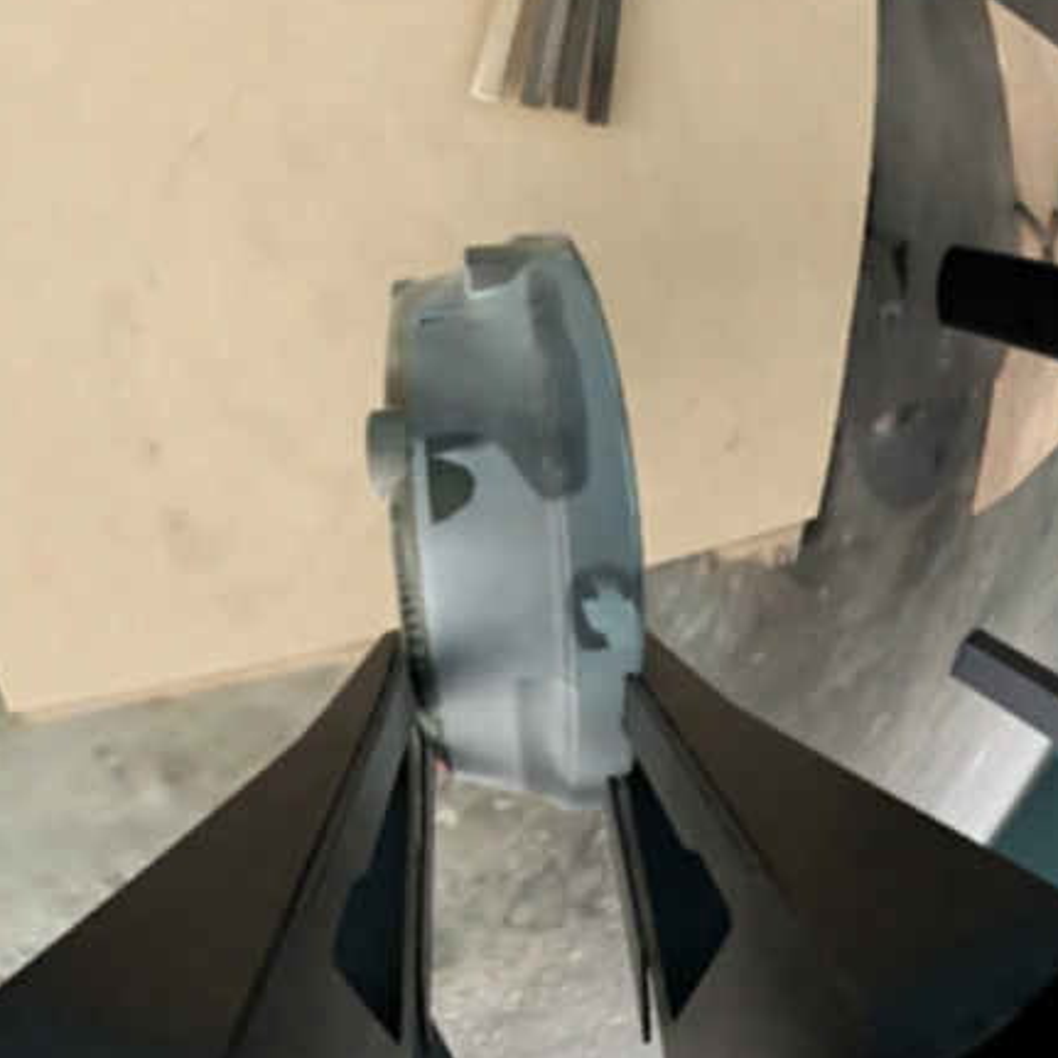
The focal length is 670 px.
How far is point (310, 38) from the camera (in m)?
0.133
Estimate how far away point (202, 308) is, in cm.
14.9
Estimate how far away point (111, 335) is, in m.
0.141
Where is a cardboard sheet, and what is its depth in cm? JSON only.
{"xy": [1037, 131], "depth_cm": 30.7}
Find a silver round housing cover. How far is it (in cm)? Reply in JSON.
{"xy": [511, 514], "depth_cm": 7.9}
